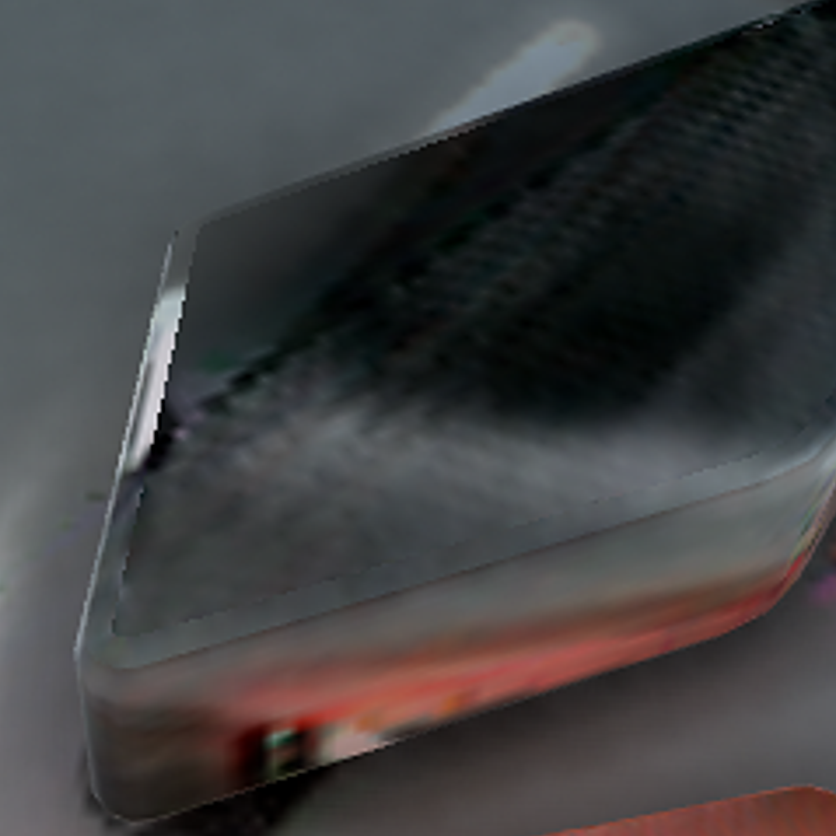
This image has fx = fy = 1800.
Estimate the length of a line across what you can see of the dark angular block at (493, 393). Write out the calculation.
Physical size ≈ 5.5 cm
Edge pixels: (406, 144), (594, 678)
Size in pixels = √((594 − 406)² + (678 − 144)²) = 566 px
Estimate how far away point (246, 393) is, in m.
0.154
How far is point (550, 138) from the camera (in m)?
0.181
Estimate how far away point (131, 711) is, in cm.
13.8
